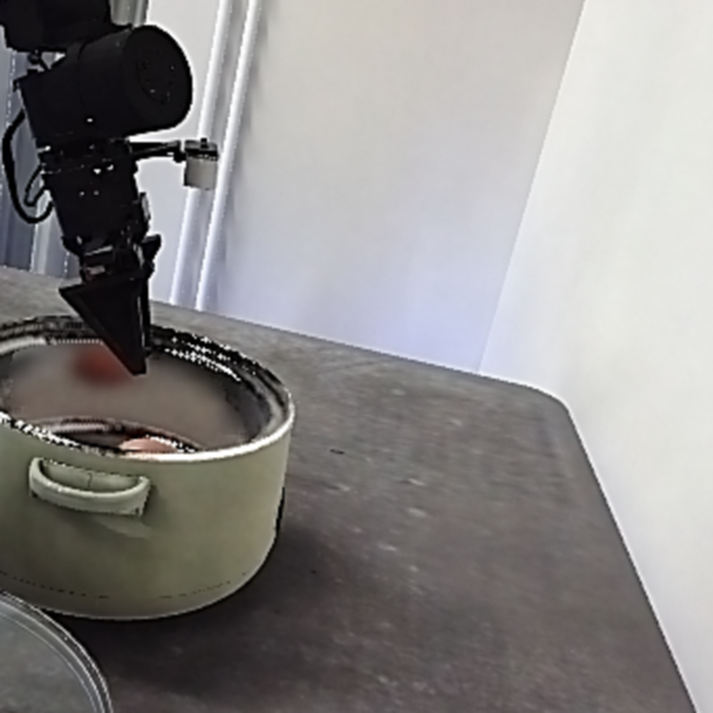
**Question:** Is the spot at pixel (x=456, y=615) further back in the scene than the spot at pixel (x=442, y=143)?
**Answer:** No

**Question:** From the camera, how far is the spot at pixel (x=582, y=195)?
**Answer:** Approximately 1.50 m

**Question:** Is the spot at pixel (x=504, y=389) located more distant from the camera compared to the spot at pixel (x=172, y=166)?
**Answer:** No

